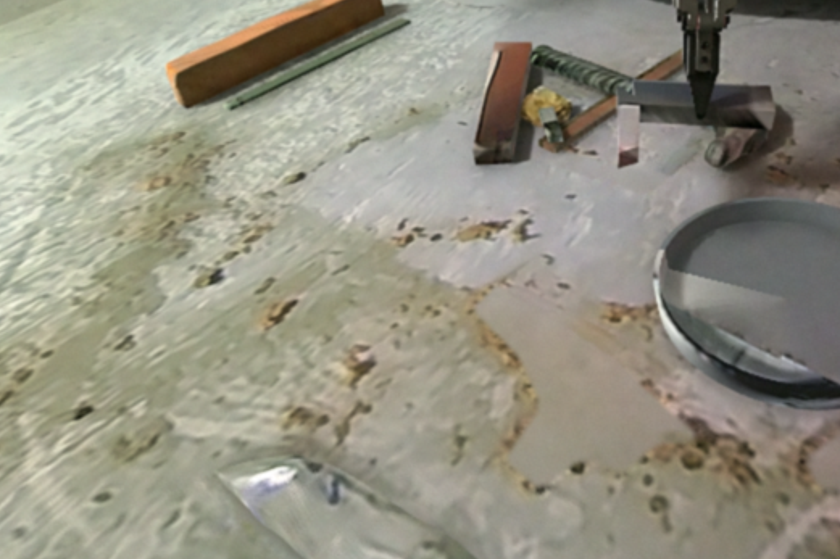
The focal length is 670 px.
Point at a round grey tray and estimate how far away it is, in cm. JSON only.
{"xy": [769, 327], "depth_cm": 43.9}
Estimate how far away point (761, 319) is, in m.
0.445
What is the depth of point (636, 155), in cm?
45.5
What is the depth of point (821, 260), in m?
0.479
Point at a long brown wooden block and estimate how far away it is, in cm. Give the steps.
Location: (202, 79)
Edge pixels: (265, 19), (286, 62)
Size in pixels = sqrt((286 - 265)^2 + (62 - 19)^2) = 48 px
True size: about 6.3 cm
Depth = focal length * true size / size in pixels = 670 * 6.3 / 48 = 87.9 cm
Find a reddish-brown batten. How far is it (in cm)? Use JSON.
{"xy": [502, 86], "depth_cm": 72.4}
